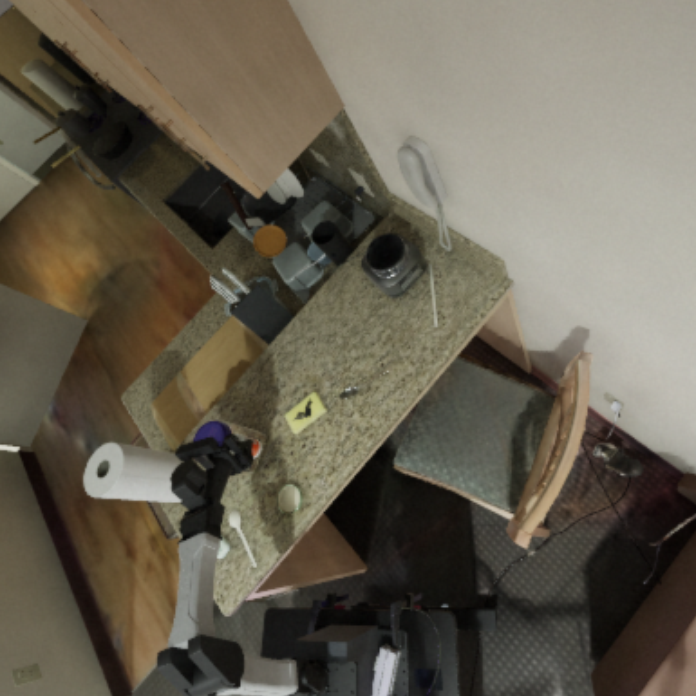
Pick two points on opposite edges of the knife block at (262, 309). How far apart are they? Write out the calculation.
Actual size ≈ 13.3 cm
Endpoints: (248, 327), (274, 296)
Size in the image = √((274 − 248)² + (327 − 296)²) = 40 px
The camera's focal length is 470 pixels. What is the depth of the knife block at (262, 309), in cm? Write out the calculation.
Distance = focal length × actual size / size in the image = 470 × 13.3 / 40 = 156.3 cm
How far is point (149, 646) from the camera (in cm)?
226.0
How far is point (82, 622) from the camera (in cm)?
231.3
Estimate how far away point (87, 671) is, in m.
2.136
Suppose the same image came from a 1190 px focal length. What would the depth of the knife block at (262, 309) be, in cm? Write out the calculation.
Distance = focal length × actual size / size in the image = 1190 × 13.3 / 40 = 395.7 cm
